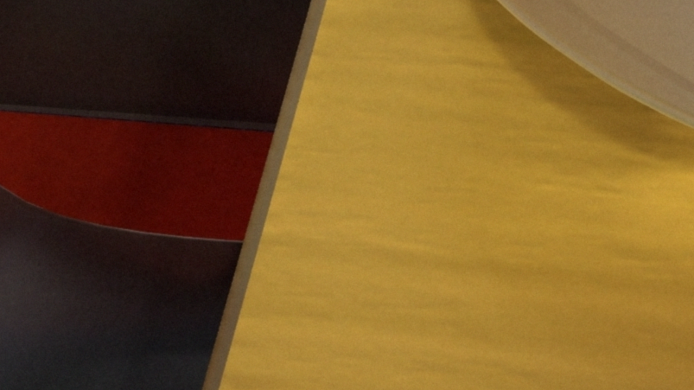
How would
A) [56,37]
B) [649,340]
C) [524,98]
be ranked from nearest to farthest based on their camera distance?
[649,340], [524,98], [56,37]

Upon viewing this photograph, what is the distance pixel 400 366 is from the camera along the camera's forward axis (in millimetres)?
588

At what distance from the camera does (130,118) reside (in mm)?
1634

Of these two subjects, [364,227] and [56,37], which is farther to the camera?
[56,37]

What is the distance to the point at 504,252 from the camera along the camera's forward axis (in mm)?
602

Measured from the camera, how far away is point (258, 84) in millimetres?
1600

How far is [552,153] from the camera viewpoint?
61.5cm

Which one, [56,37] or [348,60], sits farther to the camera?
[56,37]

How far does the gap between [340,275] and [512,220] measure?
1.23 inches

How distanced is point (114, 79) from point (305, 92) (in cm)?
99.2

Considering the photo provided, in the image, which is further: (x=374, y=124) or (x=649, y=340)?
(x=374, y=124)

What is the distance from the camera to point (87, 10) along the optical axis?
158.6 cm

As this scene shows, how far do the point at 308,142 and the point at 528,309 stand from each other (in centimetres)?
5.6

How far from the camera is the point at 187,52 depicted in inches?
62.75

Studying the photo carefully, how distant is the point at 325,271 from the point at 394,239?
0.044 ft

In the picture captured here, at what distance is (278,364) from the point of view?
0.592 meters

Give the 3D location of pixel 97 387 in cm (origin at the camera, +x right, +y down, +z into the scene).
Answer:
(-6.6, 5.1, 93.4)

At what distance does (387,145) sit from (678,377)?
0.074m

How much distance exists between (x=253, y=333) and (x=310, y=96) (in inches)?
2.13

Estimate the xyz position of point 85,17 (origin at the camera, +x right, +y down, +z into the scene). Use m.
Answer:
(-0.117, -0.080, 1.590)

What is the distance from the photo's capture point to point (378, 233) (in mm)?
608

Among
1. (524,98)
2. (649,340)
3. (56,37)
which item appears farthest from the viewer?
(56,37)

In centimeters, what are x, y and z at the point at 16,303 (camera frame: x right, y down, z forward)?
(-8.8, 2.9, 94.7)
